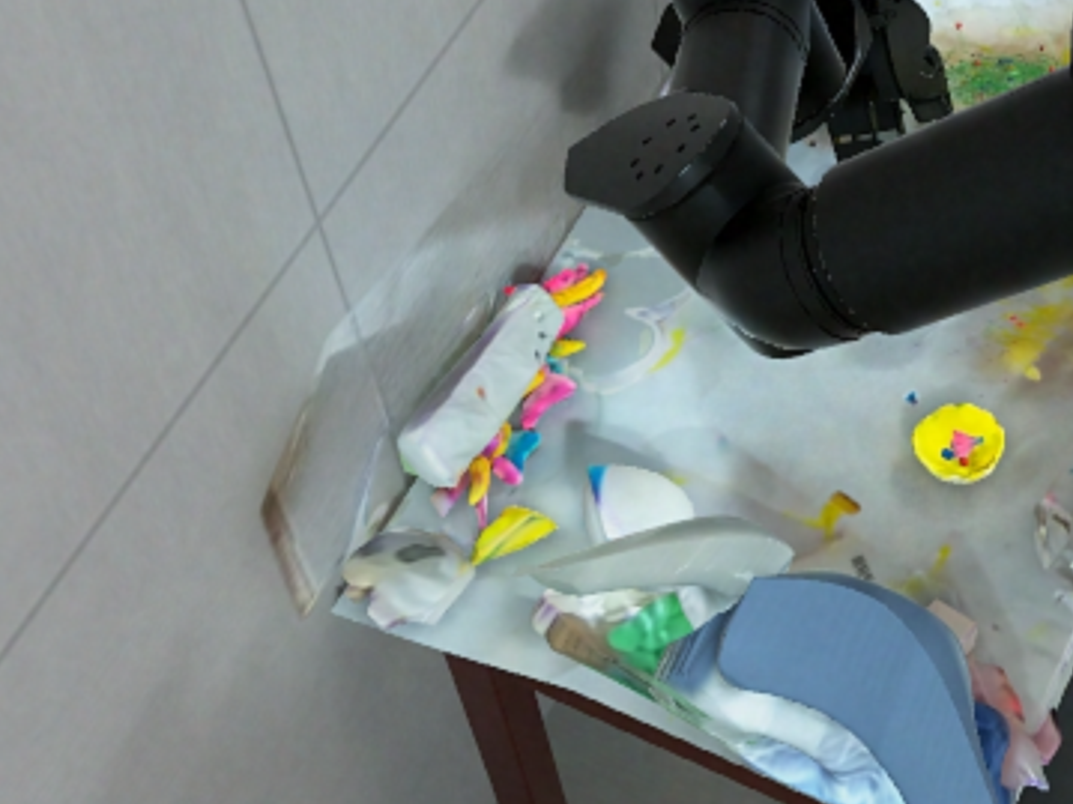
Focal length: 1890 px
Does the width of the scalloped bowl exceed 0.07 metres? No
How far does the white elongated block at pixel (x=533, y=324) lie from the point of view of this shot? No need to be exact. About 1.3 metres
